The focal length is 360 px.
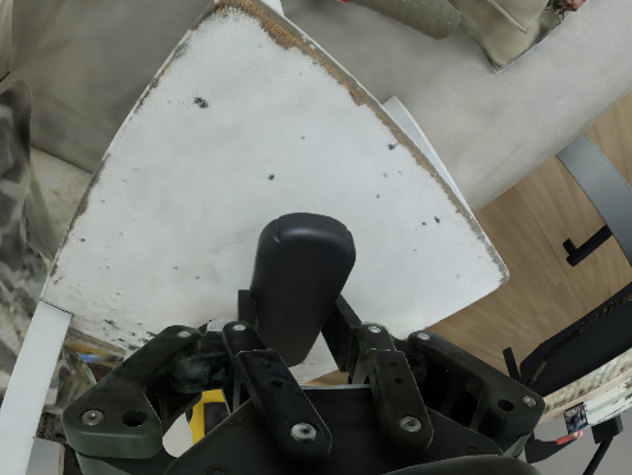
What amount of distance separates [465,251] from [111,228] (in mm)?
218

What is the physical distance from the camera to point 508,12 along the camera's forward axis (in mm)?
265

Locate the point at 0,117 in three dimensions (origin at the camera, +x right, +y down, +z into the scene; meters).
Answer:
(-0.305, -0.132, 0.250)

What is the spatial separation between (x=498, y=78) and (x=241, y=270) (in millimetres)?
402

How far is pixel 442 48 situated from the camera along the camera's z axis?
1.327 feet

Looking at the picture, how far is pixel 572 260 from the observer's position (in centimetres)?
134.0

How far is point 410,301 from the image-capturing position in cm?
26.1

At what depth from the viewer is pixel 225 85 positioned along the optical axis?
136 millimetres

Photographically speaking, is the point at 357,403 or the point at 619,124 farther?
the point at 619,124

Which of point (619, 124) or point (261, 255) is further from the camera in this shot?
point (619, 124)

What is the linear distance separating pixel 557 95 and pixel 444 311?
349 millimetres

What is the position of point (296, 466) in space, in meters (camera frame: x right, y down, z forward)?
(-0.002, 0.046, 0.063)

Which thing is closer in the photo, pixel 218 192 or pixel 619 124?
pixel 218 192

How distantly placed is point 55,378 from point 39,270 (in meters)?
0.161

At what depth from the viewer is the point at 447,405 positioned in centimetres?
11.4

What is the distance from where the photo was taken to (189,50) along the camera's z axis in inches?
4.85

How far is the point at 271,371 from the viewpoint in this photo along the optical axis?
0.088 meters
